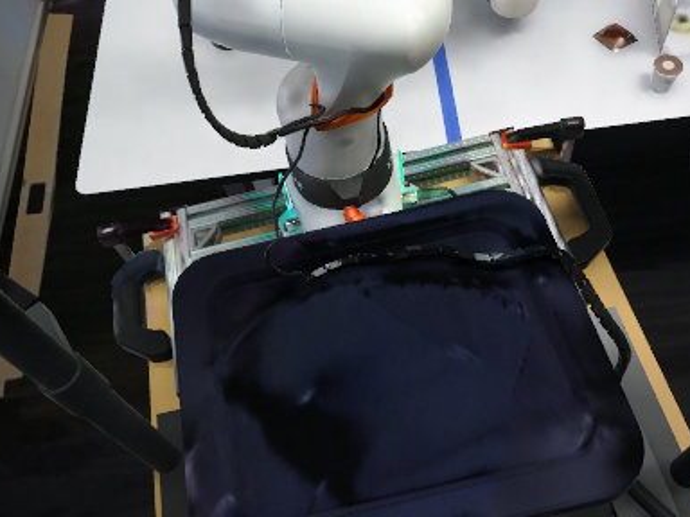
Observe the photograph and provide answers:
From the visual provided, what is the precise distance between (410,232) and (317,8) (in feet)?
0.77

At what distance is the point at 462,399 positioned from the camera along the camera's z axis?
595 mm

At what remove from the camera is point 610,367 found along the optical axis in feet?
1.90

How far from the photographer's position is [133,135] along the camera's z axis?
1.15 m

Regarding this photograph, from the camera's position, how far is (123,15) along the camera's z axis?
1.31 m

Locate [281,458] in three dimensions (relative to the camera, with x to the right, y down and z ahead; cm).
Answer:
(-5.5, 17.3, 58.8)

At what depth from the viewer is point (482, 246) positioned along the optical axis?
2.200 ft

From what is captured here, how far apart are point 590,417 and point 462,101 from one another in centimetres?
66.3

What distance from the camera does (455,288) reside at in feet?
2.14

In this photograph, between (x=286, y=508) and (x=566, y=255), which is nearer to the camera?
(x=286, y=508)

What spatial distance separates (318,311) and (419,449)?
0.536 ft

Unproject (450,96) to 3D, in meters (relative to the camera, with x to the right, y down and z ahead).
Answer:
(0.172, -0.267, 1.110)

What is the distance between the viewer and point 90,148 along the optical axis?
1.15 m

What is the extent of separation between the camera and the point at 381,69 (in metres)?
0.58

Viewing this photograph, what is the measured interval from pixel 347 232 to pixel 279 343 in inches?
5.16

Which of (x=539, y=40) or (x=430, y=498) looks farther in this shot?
(x=539, y=40)

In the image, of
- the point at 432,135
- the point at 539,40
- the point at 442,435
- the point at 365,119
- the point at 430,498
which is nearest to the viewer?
the point at 430,498
